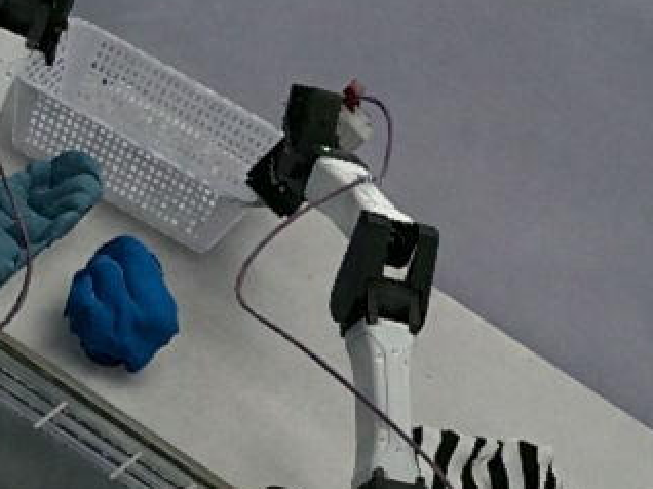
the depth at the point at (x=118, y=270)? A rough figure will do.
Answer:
Roughly 3.8 metres
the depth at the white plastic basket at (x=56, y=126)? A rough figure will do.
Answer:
Roughly 4.2 metres
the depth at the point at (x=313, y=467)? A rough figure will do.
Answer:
Roughly 3.8 metres
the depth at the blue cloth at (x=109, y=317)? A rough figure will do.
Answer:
Roughly 3.7 metres
